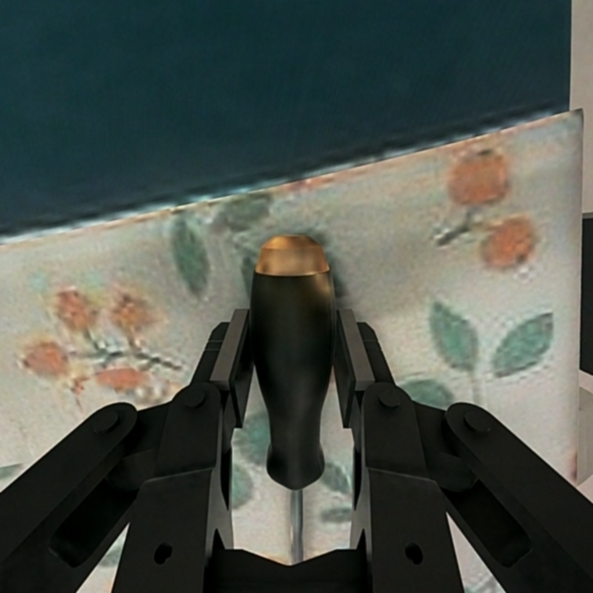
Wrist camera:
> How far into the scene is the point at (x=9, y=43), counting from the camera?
103 millimeters
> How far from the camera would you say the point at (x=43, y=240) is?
117 millimeters
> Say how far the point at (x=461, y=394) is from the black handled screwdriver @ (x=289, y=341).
98 millimeters
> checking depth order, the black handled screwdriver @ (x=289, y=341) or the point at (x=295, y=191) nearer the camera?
The black handled screwdriver @ (x=289, y=341)
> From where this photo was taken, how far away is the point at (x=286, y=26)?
102 millimeters
